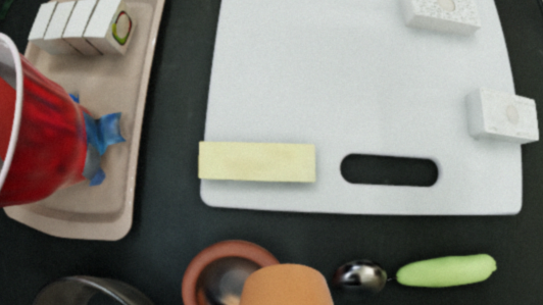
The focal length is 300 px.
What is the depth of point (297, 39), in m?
0.215
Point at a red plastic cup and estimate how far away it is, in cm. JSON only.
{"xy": [54, 129], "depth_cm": 13.3}
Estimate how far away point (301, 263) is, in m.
0.204
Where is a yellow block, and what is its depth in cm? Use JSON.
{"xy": [211, 153], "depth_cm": 19.3}
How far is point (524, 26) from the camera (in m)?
0.229
